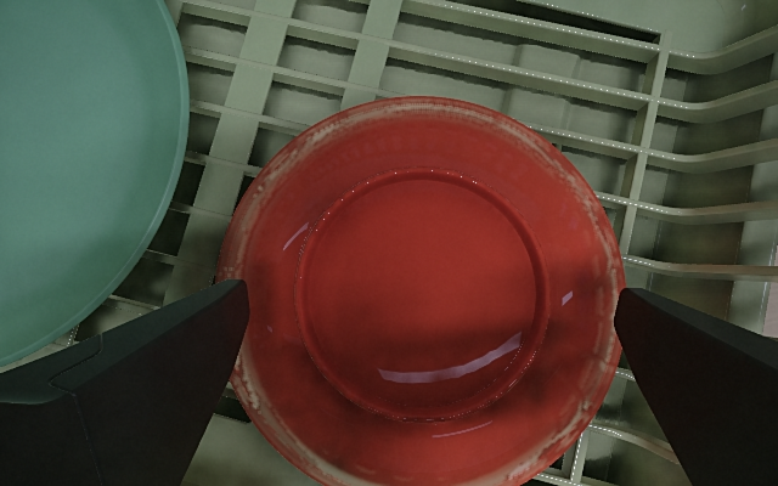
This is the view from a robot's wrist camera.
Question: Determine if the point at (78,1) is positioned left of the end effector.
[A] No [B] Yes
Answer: B

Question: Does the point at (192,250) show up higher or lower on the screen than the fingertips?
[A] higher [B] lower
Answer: A

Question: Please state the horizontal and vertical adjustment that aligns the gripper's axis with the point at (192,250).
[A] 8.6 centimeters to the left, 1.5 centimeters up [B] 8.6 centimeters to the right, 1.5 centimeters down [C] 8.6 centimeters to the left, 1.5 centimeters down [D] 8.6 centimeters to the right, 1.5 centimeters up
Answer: C

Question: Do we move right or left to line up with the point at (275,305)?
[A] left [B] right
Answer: A

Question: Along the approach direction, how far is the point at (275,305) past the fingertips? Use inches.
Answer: 0.6 inches

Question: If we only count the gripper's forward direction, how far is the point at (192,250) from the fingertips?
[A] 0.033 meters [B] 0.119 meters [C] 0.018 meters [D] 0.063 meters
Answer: D

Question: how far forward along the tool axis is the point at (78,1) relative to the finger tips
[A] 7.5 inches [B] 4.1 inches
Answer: B

